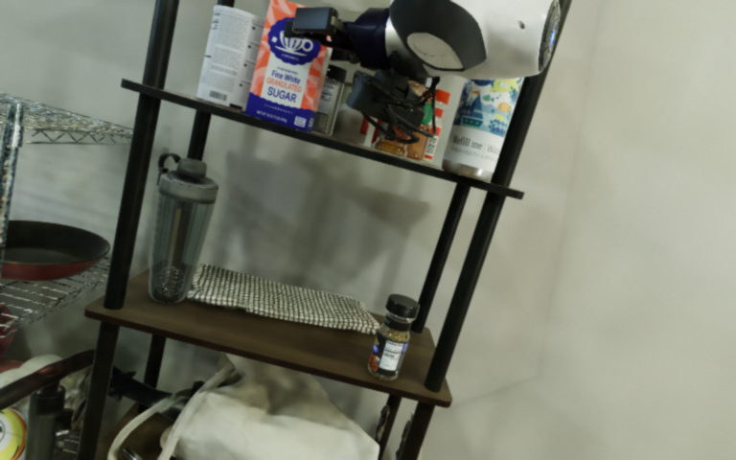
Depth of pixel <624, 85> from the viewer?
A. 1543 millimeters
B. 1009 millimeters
B.
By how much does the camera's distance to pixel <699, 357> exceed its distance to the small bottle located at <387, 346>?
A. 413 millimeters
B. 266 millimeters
A.
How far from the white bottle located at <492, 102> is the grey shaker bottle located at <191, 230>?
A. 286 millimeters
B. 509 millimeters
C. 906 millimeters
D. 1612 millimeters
B.
